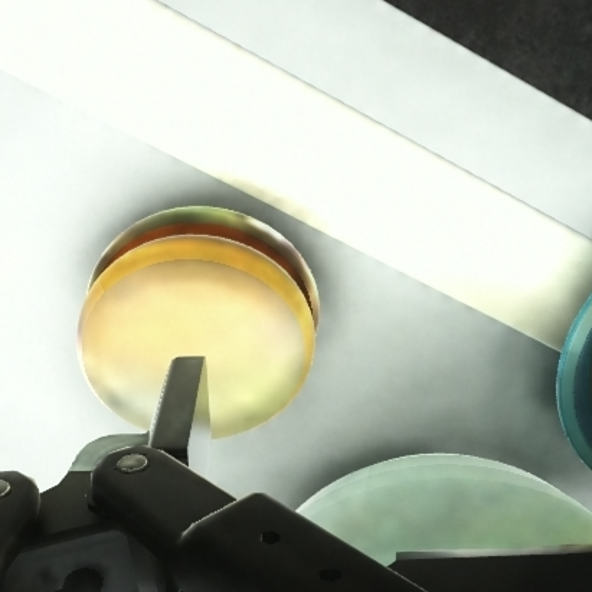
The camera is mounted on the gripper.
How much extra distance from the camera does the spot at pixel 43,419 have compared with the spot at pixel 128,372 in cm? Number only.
4.8
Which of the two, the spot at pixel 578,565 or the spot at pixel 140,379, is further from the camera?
spot at pixel 140,379
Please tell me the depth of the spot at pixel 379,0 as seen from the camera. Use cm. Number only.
20.1
